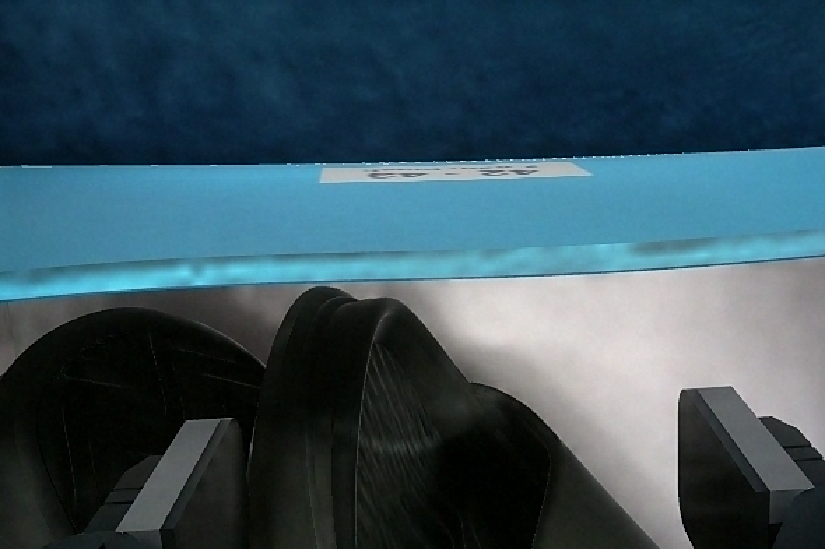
To line up with the spot at pixel (385, 373), the gripper must shift left.
To line up with the spot at pixel (330, 330), the gripper must shift left.
To line up with the spot at pixel (393, 85), the gripper must shift left.
Along the gripper's pointing direction, the spot at pixel (393, 85) lies ahead of the fingertips by 9.2 cm.
Measured along the approach axis, the fingertips are short of the spot at pixel (385, 373) by 5.0 cm.
